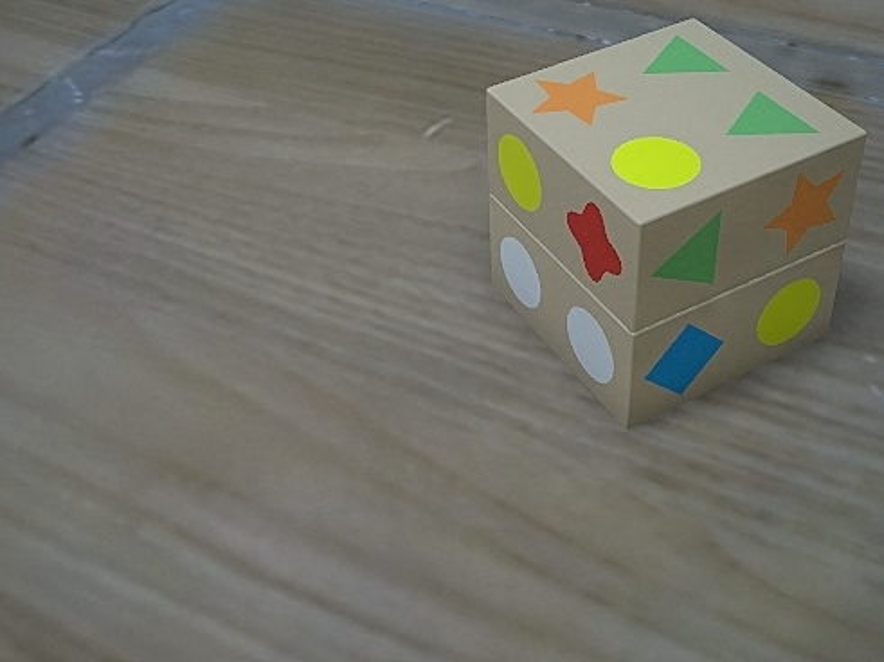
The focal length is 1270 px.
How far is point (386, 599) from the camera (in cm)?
21.2
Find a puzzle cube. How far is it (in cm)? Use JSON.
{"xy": [699, 259], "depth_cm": 22.1}
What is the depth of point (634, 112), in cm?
23.4
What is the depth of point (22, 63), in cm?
35.6
